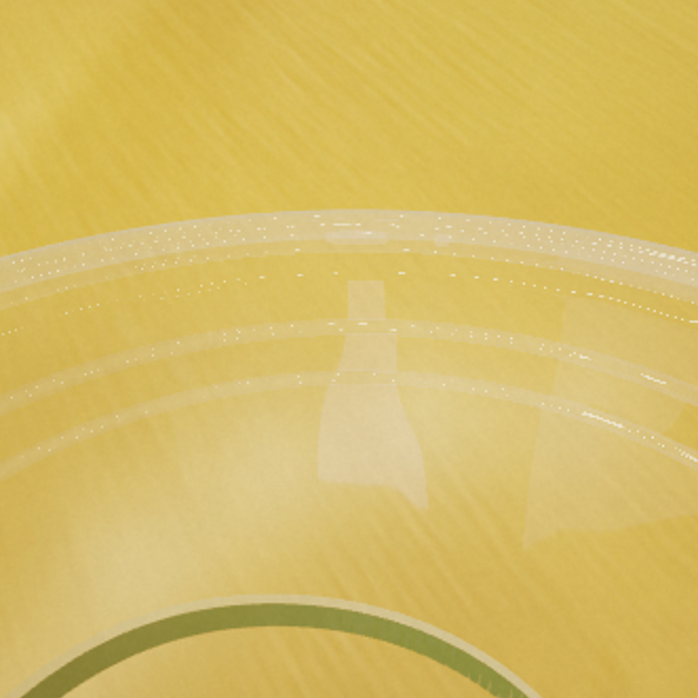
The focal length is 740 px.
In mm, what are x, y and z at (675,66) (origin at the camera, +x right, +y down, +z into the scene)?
(154, -133, 360)

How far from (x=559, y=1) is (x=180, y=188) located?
0.232m

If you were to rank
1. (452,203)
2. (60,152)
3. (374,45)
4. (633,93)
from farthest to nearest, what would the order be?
1. (374,45)
2. (633,93)
3. (60,152)
4. (452,203)

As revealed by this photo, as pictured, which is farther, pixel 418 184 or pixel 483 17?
pixel 483 17

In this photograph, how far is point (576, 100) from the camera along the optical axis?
343 mm

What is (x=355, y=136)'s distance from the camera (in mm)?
327

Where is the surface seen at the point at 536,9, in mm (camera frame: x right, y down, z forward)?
(96, -173, 394)

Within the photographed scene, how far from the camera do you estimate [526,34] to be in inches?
14.91

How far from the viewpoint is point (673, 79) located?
1.159 feet

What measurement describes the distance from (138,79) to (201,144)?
0.199ft

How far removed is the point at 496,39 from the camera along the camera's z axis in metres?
0.376

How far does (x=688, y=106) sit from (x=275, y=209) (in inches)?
7.60

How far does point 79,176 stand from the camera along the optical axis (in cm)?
31.1

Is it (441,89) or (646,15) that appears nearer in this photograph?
(441,89)

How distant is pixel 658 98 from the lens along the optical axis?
0.344 m

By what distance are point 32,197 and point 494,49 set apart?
8.81 inches

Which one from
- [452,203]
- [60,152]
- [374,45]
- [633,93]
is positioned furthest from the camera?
[374,45]

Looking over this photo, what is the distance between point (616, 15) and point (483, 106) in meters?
0.109

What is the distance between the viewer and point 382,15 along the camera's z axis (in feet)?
1.283

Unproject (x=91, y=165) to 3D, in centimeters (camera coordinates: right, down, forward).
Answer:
(-10.6, -7.5, 31.5)

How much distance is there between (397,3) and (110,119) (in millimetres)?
164

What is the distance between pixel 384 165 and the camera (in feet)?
1.031

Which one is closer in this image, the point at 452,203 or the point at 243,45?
the point at 452,203
